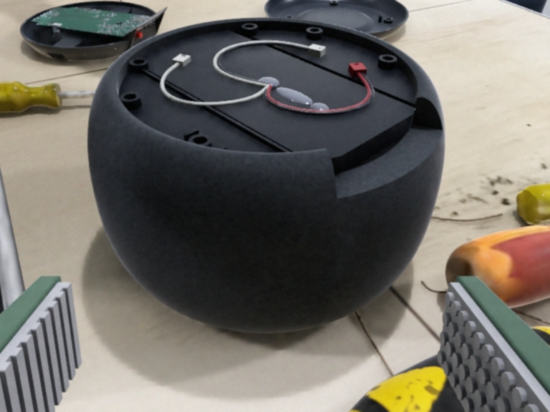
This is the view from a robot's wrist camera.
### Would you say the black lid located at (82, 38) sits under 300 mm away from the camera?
No.

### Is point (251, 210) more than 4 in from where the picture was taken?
Yes.

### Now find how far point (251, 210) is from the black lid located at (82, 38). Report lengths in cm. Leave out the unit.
38.0

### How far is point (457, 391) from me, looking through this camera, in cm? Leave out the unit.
11.0

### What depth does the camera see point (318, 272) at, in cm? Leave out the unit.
18.6

